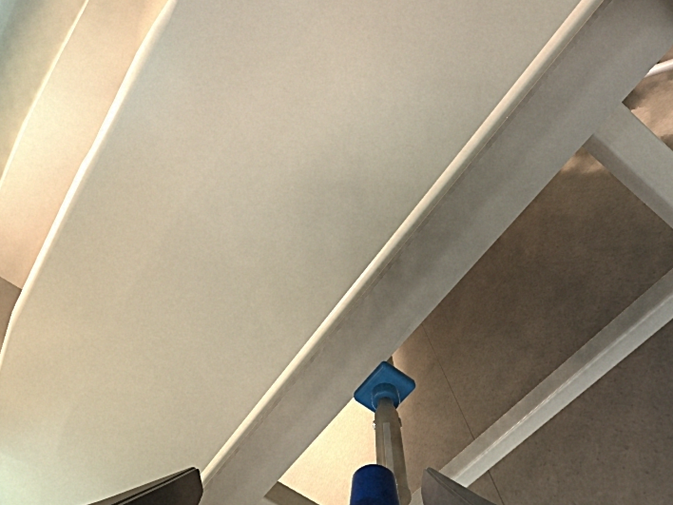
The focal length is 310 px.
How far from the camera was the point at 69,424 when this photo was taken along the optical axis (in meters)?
0.28

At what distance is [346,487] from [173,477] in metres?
1.14

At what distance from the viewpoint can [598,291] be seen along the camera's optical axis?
65.3 centimetres

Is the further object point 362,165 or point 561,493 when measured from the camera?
point 561,493

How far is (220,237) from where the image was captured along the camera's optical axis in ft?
0.75

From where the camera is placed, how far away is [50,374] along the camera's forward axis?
0.898 feet

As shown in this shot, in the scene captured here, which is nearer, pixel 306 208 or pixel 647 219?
pixel 306 208

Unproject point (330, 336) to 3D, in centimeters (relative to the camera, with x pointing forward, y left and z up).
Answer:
(30.8, 0.5, -8.2)

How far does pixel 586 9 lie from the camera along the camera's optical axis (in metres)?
0.18

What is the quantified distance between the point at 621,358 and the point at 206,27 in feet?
1.82

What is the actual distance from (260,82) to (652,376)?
0.69m

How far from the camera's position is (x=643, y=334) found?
37.6cm

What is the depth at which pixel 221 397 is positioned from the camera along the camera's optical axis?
26.6 cm

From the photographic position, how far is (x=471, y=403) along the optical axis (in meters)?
0.77

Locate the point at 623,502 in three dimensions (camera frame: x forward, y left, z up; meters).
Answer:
(0.423, -0.402, -0.351)

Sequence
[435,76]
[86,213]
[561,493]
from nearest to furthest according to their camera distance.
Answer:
1. [435,76]
2. [86,213]
3. [561,493]

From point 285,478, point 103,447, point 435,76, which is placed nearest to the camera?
point 435,76

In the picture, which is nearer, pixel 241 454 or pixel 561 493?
pixel 241 454

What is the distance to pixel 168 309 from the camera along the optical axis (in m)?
0.25

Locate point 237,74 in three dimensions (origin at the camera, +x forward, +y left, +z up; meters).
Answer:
(0.203, 0.063, 0.113)

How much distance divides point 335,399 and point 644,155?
41.3 centimetres

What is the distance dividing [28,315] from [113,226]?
0.365ft

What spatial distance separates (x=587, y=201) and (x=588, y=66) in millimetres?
790
